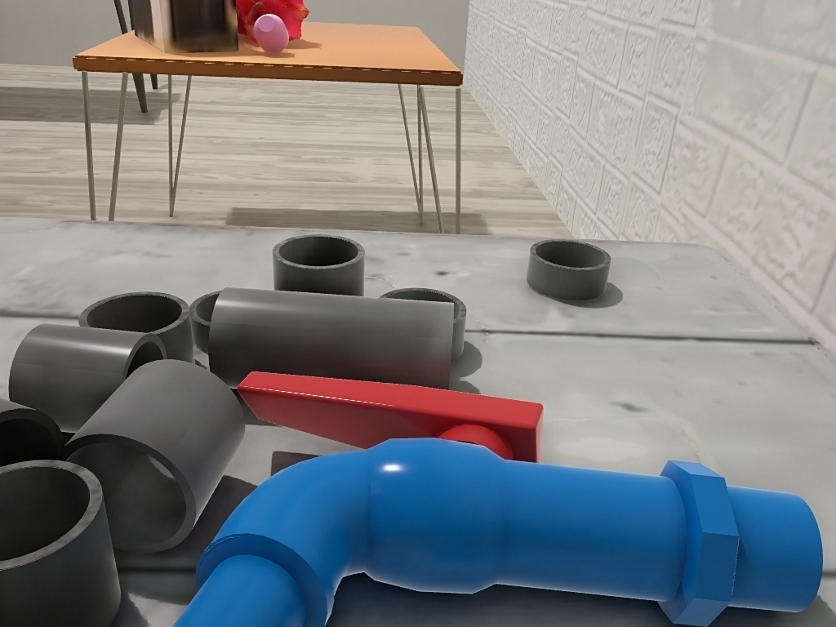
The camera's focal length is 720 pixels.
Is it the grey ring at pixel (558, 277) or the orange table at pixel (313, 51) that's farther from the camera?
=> The orange table.
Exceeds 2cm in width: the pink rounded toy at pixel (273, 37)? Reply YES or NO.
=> YES.
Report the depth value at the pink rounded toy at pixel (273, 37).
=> About 71.1cm.
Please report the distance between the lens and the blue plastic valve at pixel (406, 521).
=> About 11.5cm.
